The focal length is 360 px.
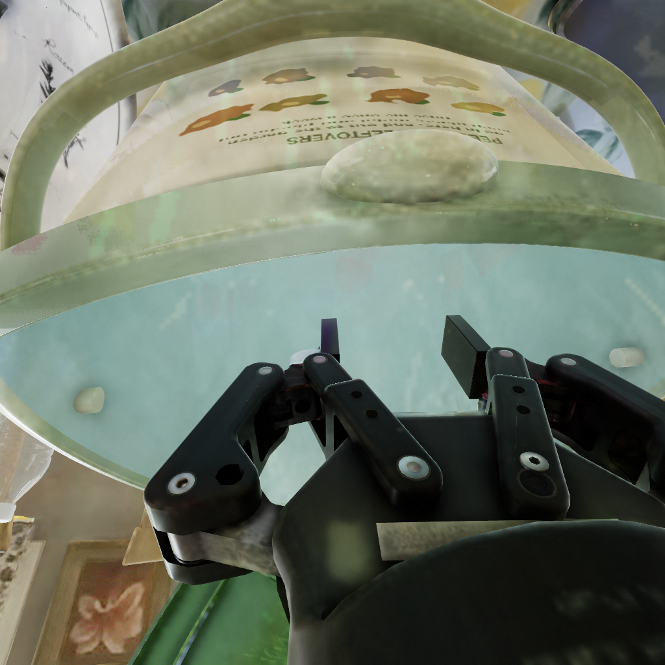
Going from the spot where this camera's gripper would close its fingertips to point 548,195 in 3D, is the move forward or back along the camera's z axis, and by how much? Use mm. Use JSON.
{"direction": "back", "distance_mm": 92}

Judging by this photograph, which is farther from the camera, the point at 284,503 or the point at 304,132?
the point at 284,503

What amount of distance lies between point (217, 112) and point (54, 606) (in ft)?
4.849

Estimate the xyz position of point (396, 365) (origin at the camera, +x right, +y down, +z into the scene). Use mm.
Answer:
(44, 23, 245)

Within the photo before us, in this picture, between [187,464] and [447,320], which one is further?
[447,320]

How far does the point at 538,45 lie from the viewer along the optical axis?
5.80 inches

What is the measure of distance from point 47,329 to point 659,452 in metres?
0.196

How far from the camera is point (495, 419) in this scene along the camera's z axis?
9.0cm

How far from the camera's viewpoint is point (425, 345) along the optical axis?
26.1cm

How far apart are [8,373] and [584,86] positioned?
0.841ft

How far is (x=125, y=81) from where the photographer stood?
5.70 inches

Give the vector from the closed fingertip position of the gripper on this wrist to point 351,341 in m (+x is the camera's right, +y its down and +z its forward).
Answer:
(-0.014, 0.006, 0.081)

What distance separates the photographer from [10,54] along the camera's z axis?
19.5 cm

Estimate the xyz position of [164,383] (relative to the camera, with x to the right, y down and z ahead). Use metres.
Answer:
(-0.093, 0.028, 0.198)

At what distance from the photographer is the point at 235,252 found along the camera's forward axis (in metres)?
0.079

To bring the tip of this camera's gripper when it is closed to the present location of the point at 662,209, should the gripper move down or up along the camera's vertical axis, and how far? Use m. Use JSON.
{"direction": "up", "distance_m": 0.030}

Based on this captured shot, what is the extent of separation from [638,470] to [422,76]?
16.8cm

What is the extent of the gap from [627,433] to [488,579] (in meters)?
0.098

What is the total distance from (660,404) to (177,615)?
240mm

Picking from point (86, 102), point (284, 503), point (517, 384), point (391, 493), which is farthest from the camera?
point (284, 503)

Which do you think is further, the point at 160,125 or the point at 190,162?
the point at 160,125

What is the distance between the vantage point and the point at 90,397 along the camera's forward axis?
0.491 ft

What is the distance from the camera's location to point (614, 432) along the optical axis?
10.2 centimetres

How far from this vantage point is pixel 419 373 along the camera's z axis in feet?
0.810

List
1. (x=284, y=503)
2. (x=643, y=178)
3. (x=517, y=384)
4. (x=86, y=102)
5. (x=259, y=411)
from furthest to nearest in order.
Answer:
(x=284, y=503), (x=643, y=178), (x=86, y=102), (x=259, y=411), (x=517, y=384)

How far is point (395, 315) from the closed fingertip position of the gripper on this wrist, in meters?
0.101

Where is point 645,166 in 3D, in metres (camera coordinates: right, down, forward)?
(0.144, -0.076, 0.163)
